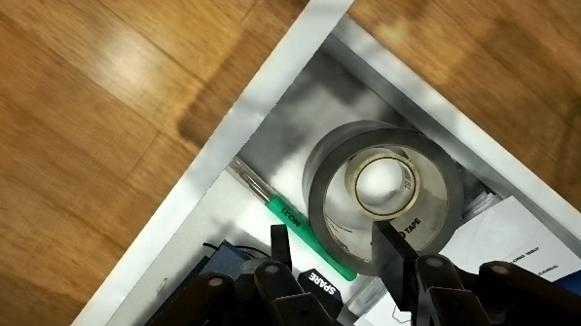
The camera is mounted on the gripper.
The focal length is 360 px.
**Question:** Is the surface at (x=340, y=98) right of the gripper or left of it? Answer in JSON.
**Answer:** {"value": "right"}

**Question:** How much reach is still needed along the approach axis to get level with the surface at (x=328, y=70) (cm)? Answer in JSON.
**Answer:** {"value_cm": 11.1}

**Question:** Say whether the surface at (x=553, y=246) is left of the gripper. Answer in JSON.
**Answer:** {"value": false}

**Question:** on the wrist cam picture how far up or down is the surface at (x=328, y=70) from where the fingers aim
Report lengths in cm. Answer in JSON. Positive means down.
**Answer:** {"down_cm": -7.8}

**Question:** Robot, how far forward along the tool axis is the surface at (x=340, y=98) from your fingertips (cm)? Answer in JSON.
**Answer:** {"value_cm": 11.1}

**Question:** How far must the jaws travel forward to reach the level of the surface at (x=553, y=246) (cm)? Answer in JSON.
**Answer:** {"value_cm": 5.7}

